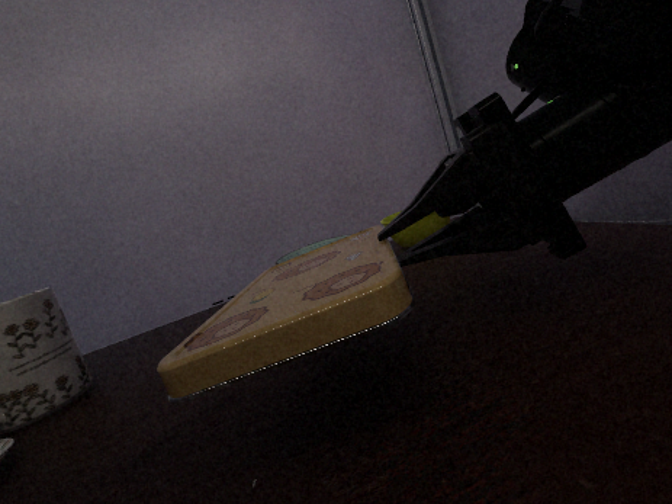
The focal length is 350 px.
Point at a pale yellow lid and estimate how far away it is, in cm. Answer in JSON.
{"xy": [312, 294], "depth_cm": 17.2}
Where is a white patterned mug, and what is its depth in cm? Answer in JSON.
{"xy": [6, 340], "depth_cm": 34.3}
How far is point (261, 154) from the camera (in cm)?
65.7
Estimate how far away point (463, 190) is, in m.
0.200
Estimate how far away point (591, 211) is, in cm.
48.3
